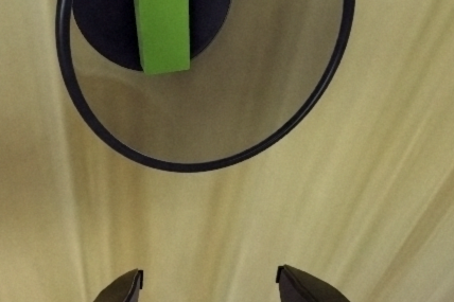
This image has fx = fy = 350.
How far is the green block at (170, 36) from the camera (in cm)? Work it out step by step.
True size ≈ 2.5 cm
Endpoints: (138, 37), (189, 36)
Size in the image = √((189 − 138)² + (37 − 36)²) = 51 px
Depth = focal length × true size / size in the image = 350 × 2.5 / 51 = 17.2 cm
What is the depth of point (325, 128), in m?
0.259
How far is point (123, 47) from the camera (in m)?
0.180
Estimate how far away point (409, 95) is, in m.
0.264
